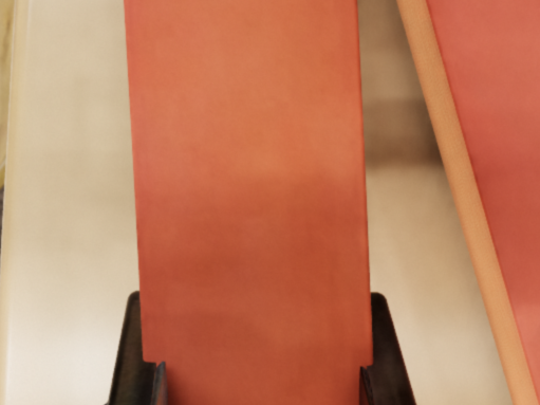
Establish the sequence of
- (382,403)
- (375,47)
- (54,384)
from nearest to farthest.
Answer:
(382,403) → (375,47) → (54,384)

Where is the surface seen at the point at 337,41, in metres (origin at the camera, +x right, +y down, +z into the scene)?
(0.010, -0.025, 0.123)

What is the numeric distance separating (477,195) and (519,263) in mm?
15

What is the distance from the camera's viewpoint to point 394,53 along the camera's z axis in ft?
0.598

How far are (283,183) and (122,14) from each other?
7.8 centimetres

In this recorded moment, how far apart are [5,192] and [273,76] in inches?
3.85

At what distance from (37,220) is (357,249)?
9.9 centimetres

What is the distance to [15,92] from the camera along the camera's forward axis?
0.186m

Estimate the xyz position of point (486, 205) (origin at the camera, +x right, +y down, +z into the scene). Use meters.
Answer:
(0.041, 0.001, 0.153)

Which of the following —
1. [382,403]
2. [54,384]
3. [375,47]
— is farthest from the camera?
[54,384]

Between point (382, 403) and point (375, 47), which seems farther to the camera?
point (375, 47)

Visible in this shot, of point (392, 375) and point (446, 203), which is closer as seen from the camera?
point (392, 375)

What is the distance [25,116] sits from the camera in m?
0.186

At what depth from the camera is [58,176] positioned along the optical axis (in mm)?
190

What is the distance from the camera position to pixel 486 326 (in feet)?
0.655

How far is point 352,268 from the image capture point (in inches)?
4.89

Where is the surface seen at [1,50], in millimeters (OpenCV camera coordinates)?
(-165, -94, 484)

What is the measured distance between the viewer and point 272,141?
123 millimetres

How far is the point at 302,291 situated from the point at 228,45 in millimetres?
39

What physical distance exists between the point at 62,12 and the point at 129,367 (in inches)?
3.68

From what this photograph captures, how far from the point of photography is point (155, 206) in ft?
0.403

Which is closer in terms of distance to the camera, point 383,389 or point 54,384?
point 383,389

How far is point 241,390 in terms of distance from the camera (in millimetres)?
124
